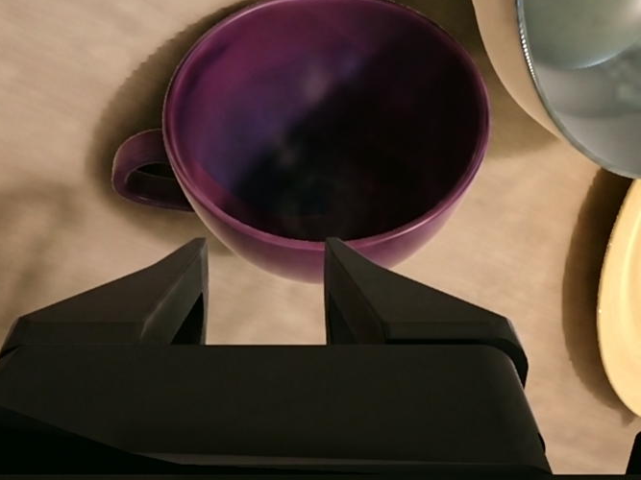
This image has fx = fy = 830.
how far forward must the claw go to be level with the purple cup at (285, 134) About 12.3 cm.
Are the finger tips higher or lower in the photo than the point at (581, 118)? The finger tips are lower in the photo.
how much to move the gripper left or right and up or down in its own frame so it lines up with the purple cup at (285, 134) It's 0.7 cm right and 2.1 cm down in the gripper's frame.
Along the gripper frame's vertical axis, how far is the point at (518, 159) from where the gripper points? For the arm to point straight at the point at (518, 159), its up/down shift in the gripper's own frame is 5.4 cm down.
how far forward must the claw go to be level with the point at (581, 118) About 13.5 cm.
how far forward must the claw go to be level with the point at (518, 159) About 17.0 cm.
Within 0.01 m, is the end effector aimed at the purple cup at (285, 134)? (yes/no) no
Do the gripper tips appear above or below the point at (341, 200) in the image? In the image, the gripper tips are below the point at (341, 200).
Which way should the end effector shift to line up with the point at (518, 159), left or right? Confirmed: right.
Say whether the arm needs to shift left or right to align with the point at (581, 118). For the point at (581, 118), it's right.
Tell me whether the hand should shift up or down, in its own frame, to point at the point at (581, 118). For pointing at the point at (581, 118), the required vertical shift in the gripper's own frame is down.
